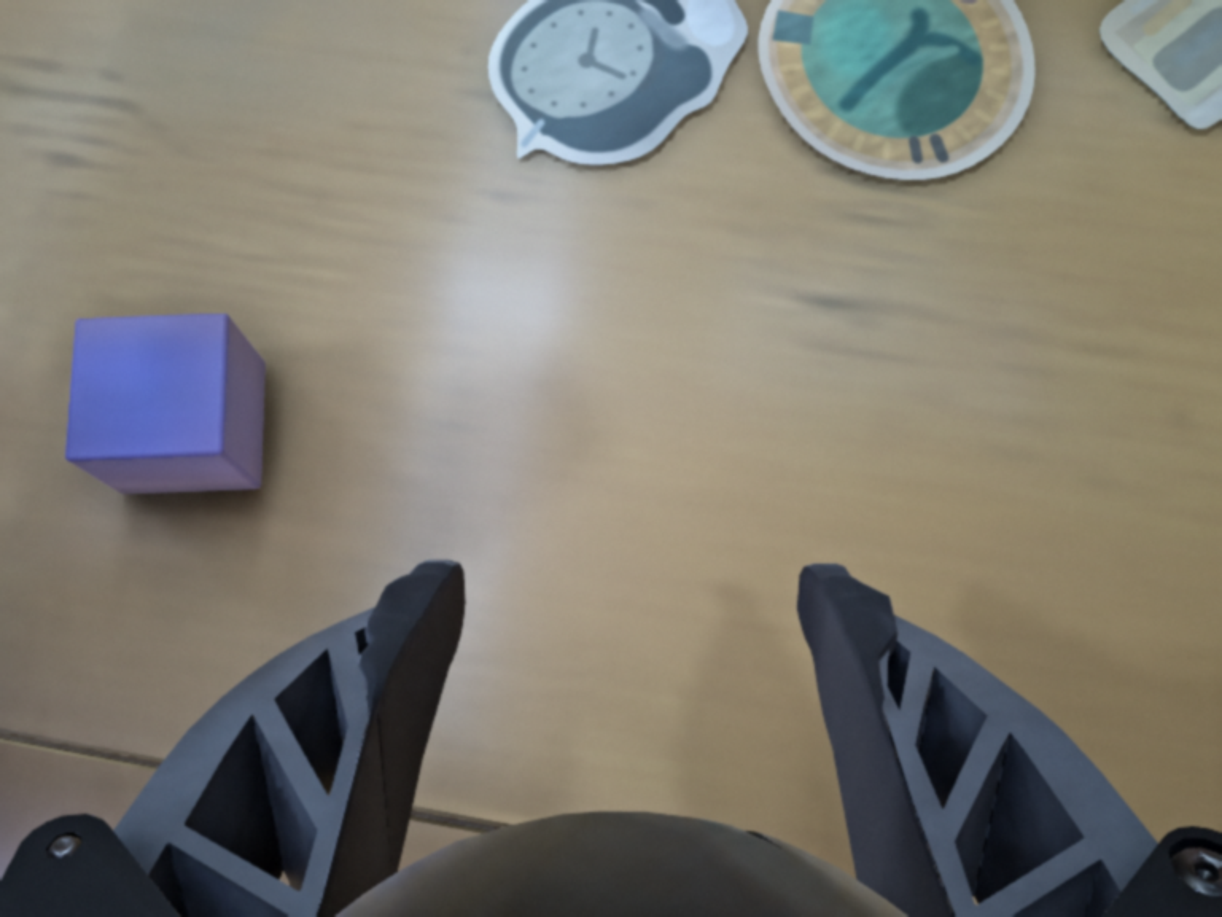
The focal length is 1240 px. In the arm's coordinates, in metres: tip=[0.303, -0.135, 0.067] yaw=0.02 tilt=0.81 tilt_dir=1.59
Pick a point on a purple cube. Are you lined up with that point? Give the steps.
Purple cube: pixel (155, 435)
Where the gripper would land if lowered straight down: (612, 673)
Offset right in the image ≈ -0.086 m
Offset up in the image ≈ 0.042 m
Image right, in the arm's axes = (cos(yaw), sin(yaw)) = (cos(0.02), sin(0.02)) = (1.000, 0.020)
Image up, in the arm's axes = (-sin(yaw), cos(yaw)) = (-0.020, 1.000)
Move = offset right × image right + offset up × image up = -0.086 × (1.000, 0.020) + 0.042 × (-0.020, 1.000) = (-0.087, 0.040) m
Target = tip + move = (0.303, -0.135) + (-0.087, 0.040) = (0.216, -0.095) m
Length of the move = √((-0.087)² + 0.040²) = 0.096 m
Lined up (within 0.02 m)? 0.096 ≥ 0.02, so no
